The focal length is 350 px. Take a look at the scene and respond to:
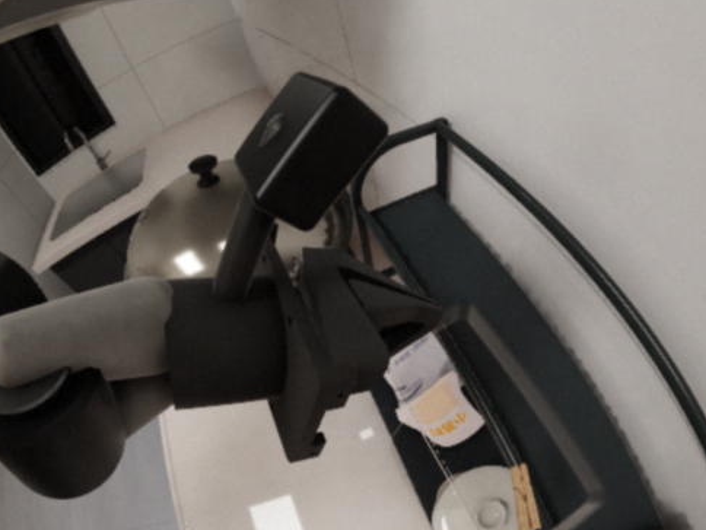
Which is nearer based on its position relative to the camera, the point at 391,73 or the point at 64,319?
the point at 64,319

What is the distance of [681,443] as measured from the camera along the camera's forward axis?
15.4 cm

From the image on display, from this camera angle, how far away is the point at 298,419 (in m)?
0.122

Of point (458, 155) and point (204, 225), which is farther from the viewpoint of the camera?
point (204, 225)

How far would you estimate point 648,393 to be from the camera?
0.620 feet

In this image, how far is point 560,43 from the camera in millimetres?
162

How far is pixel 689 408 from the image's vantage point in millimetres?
128

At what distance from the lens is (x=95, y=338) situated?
8.7 cm

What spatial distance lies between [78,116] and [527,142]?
1.921 metres

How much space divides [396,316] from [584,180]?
168 millimetres

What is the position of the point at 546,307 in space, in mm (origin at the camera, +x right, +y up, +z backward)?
(186, -38, -303)

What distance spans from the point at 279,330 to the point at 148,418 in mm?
69

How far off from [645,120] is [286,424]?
236 mm

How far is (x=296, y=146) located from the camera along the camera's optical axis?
8.8 centimetres

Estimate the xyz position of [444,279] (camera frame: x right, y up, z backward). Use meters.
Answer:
(0.082, -0.013, -0.312)

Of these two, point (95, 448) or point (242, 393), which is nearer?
point (95, 448)

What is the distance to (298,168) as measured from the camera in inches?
3.58

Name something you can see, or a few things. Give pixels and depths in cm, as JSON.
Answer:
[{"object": "wooden clothespin", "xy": [530, 520], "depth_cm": 12.8}, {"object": "clear shallow container", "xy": [458, 386], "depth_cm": 18.9}, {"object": "black metal shelf", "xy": [461, 263], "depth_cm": 32.0}]
